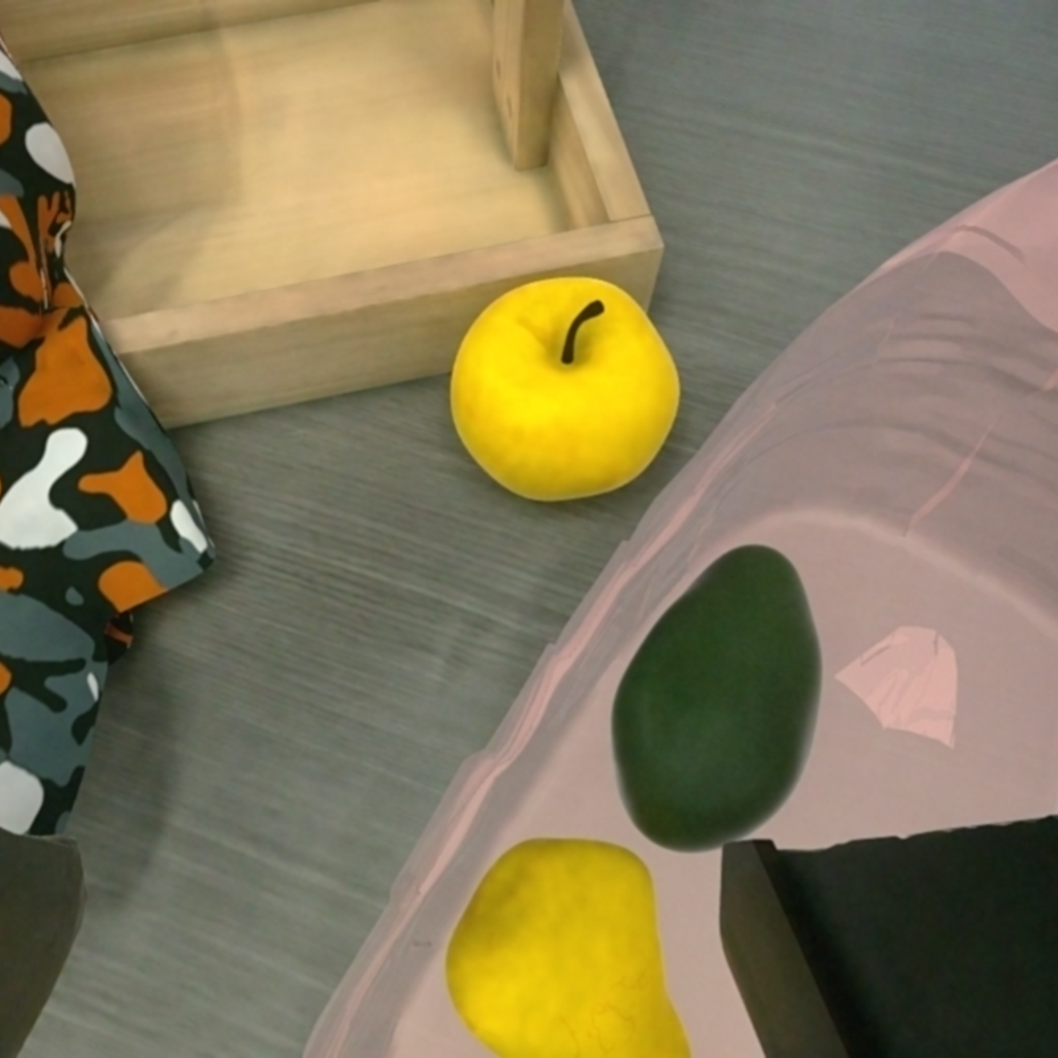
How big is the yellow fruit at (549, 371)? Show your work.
Real span ≈ 7.5 cm
Opposite edges: (500, 297), (624, 484)
Span in pixels = sqrt((624 - 500)^2 + (484 - 297)^2) = 224 px
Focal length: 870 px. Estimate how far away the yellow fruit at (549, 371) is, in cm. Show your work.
Distance from the camera = focal length * real span / span in pixels = 870 * 7.5 / 224 = 29.1 cm
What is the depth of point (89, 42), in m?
0.430
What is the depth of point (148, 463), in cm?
30.6
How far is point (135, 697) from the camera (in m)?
0.314
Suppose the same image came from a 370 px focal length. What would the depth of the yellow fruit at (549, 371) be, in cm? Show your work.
Distance from the camera = focal length * real span / span in pixels = 370 * 7.5 / 224 = 12.4 cm
